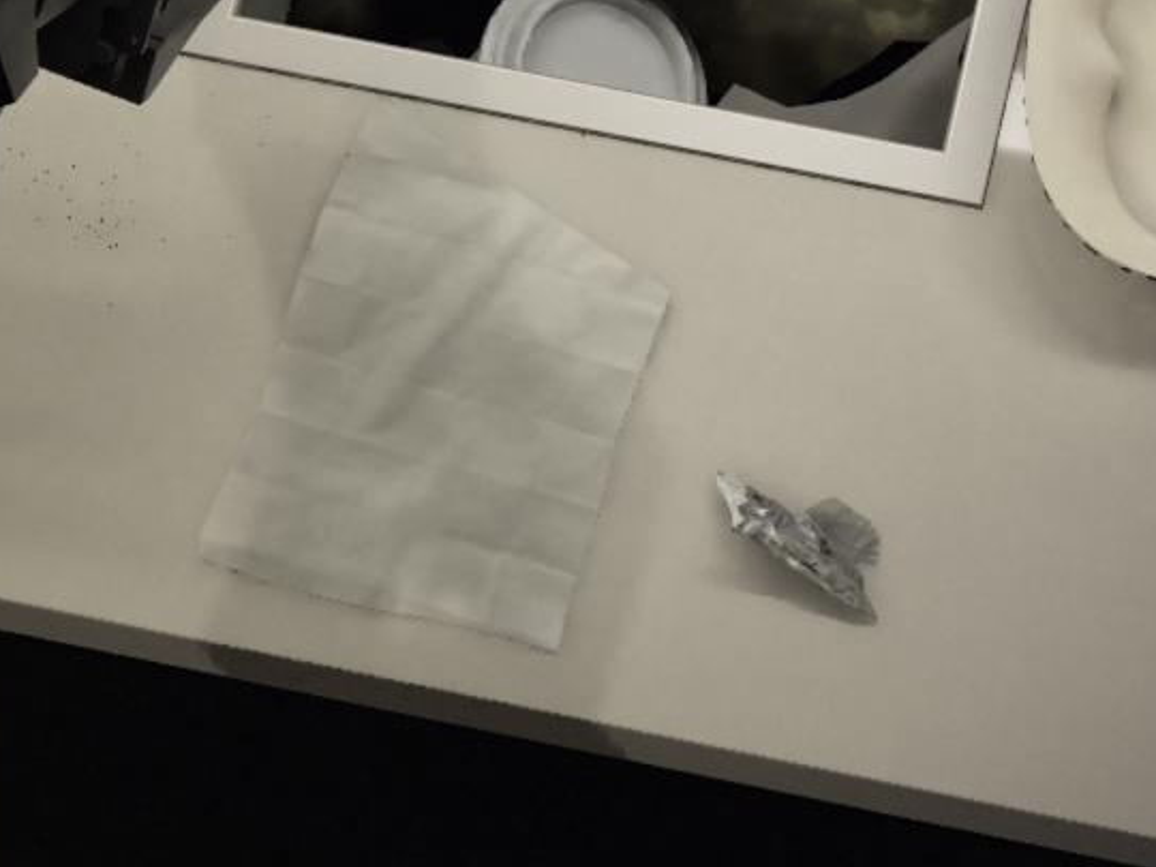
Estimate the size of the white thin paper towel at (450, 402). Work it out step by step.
Real size ≈ 15.6 cm
Opposite edges: (372, 609), (528, 199)
Size in the image = √((528 − 372)² + (609 − 199)²) = 439 px
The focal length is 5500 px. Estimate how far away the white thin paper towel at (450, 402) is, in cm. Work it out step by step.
Distance from the camera = focal length × real size / size in the image = 5500 × 15.6 / 439 = 195.4 cm
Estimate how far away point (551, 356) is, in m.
1.873
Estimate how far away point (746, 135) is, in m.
1.900
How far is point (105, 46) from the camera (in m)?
1.783
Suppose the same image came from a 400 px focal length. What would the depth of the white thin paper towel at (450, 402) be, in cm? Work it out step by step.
Distance from the camera = focal length × real size / size in the image = 400 × 15.6 / 439 = 14.2 cm
